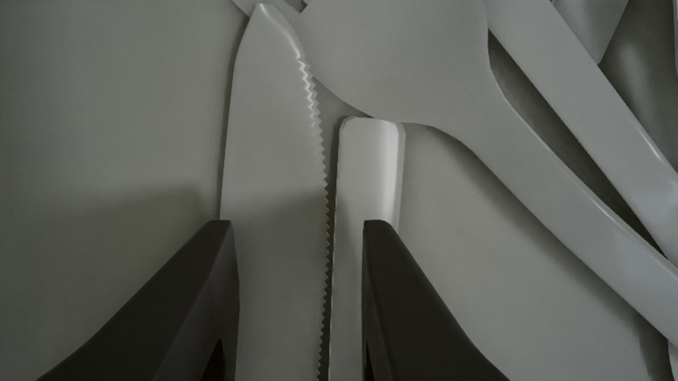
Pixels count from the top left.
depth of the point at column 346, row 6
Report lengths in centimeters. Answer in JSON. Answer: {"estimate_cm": 10.7}
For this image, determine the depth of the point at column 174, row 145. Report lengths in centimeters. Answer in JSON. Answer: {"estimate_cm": 11.5}
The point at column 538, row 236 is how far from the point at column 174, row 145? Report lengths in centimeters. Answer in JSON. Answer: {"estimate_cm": 5.6}
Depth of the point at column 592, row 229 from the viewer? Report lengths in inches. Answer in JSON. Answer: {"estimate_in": 4.0}
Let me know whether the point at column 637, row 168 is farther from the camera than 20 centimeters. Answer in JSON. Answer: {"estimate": false}
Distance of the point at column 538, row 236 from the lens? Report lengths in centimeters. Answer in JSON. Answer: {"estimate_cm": 11.7}
